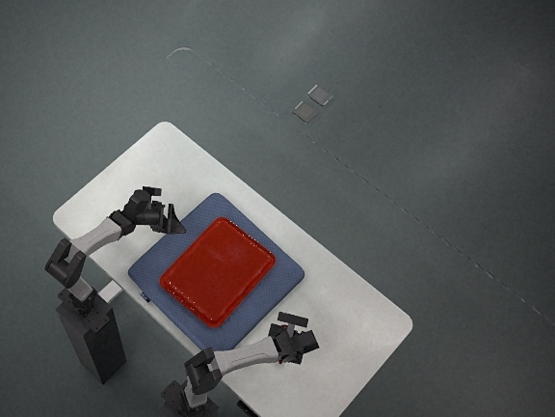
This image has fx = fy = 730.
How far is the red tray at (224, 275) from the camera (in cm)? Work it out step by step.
Real span ≈ 34.1 cm
Edge pixels: (185, 306), (248, 235)
Apparent span = √((248 - 185)² + (306 - 235)²) = 95 px
Distance = focal length × real span / apparent span = 730 × 34.1 / 95 = 262.0 cm
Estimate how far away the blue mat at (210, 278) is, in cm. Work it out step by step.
Real span ≈ 45.6 cm
Edge pixels: (169, 319), (260, 229)
Apparent span = √((260 - 169)² + (319 - 229)²) = 128 px
Distance = focal length × real span / apparent span = 730 × 45.6 / 128 = 260.1 cm
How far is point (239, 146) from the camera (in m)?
3.655
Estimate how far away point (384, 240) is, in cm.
342.3
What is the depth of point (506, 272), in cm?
335.5
